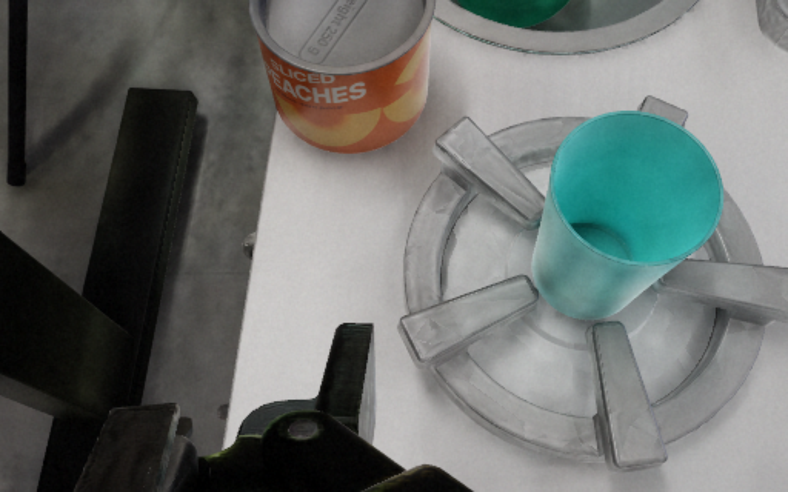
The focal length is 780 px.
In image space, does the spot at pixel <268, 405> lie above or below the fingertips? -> Below
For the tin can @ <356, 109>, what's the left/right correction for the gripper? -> Left by 5.8 cm
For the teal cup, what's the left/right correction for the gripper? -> Right by 3.2 cm
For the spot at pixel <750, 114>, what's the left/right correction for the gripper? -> Right by 10.0 cm
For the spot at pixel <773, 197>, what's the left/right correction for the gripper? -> Right by 10.4 cm
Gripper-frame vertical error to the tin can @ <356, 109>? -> Up by 2.8 cm
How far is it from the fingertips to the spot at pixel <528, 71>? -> 18.9 cm
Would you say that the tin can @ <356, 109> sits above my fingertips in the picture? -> Yes
